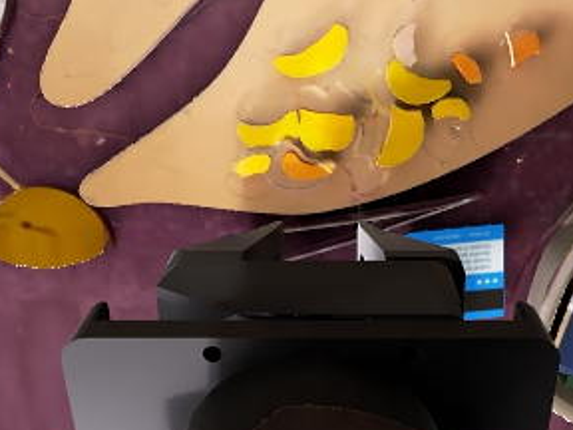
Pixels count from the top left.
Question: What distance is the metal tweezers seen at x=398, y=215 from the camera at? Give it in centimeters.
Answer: 26.8 cm.

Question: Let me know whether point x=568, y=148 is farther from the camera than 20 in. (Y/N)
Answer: N.

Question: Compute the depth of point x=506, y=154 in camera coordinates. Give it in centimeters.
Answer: 25.9 cm.

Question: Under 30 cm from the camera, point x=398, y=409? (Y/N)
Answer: Y.

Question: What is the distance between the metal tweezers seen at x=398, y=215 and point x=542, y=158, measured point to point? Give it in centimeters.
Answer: 7.3 cm.

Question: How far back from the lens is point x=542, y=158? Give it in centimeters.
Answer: 25.9 cm.

